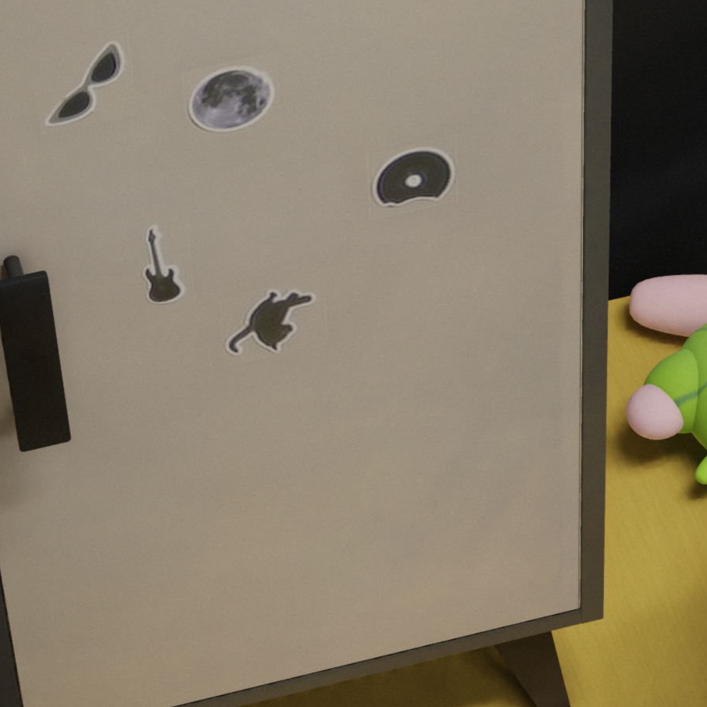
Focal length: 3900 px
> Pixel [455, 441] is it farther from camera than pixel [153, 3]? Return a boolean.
true
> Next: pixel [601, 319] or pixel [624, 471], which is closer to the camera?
Pixel [601, 319] is nearer.
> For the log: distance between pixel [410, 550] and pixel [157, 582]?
That's roughly 0.16 m.
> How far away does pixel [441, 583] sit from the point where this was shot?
Pixel [441, 583] sits about 2.47 m away.
